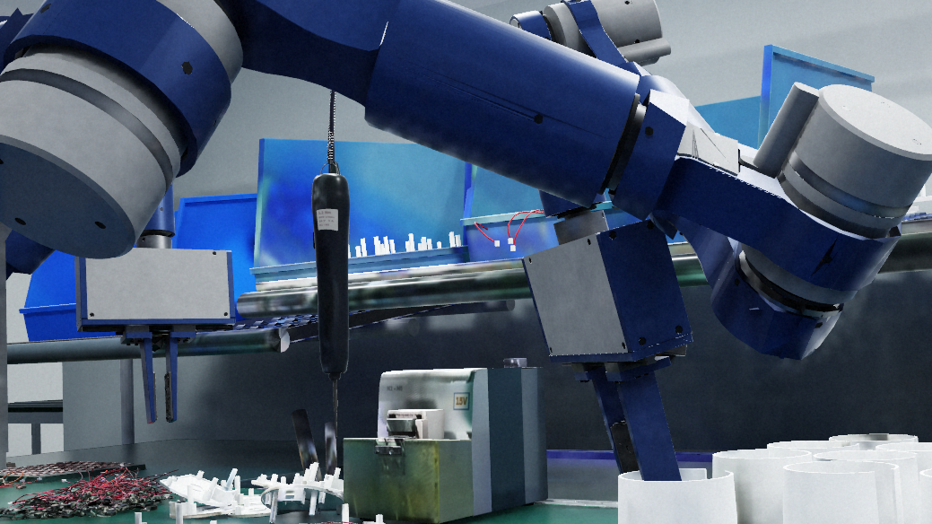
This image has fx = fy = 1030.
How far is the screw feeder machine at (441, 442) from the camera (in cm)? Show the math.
Real span: about 21.3 cm
Edges: (343, 446), (546, 439)
Span in the image = sqrt((546 - 343)^2 + (446 - 439)^2) = 203 px
Distance = focal length * real span / span in the image = 1030 * 21.3 / 203 = 108.1 cm
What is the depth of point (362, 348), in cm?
232.3
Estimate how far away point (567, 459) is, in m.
1.661
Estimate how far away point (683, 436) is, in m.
1.915
